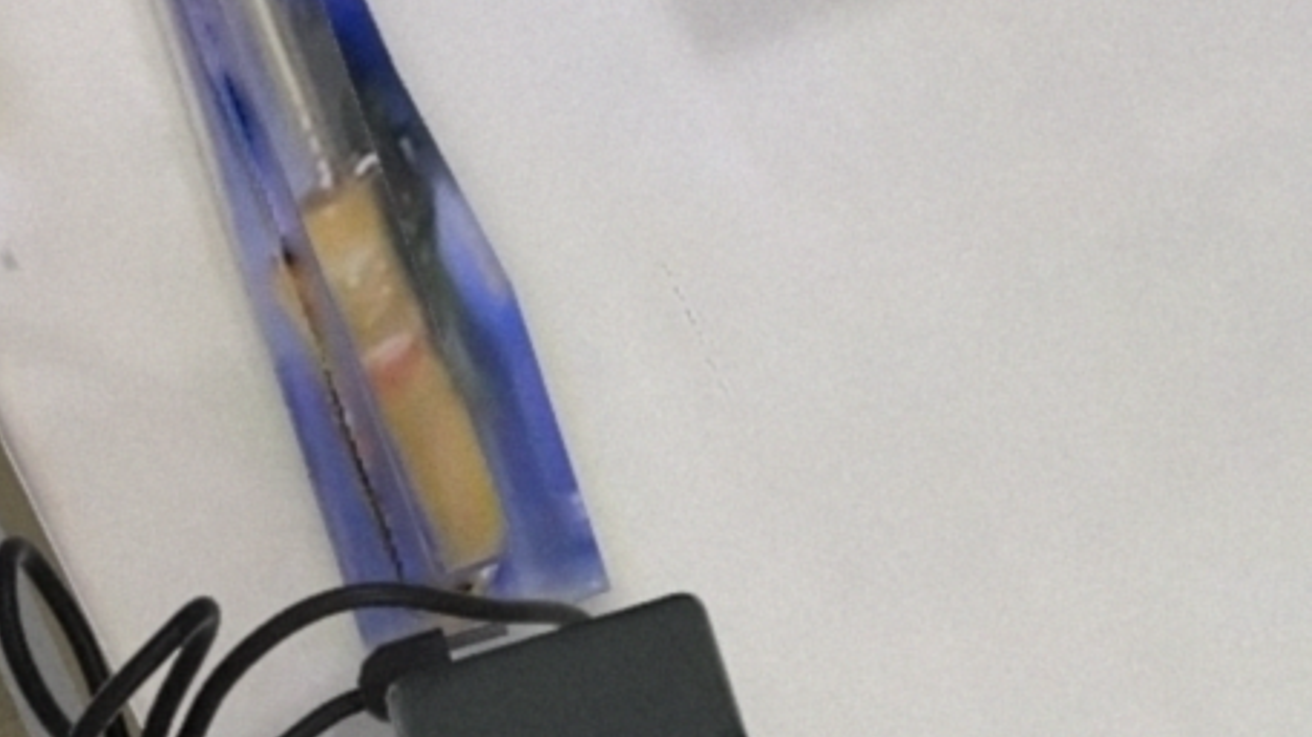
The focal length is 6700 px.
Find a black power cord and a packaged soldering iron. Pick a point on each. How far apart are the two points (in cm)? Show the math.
Black power cord: at (553, 611), depth ≈ 187.6 cm
Packaged soldering iron: at (338, 237), depth ≈ 197.8 cm
Gap across the image ≈ 11.9 cm
Depth gap = 197.8 − 187.6 = 10.2 cm
Total distance = √(gap across the image² + depth gap²) = √(11.9² + 10.2²) = 15.7 cm
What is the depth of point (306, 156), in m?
1.984
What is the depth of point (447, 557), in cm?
195.2
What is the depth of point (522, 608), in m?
1.859
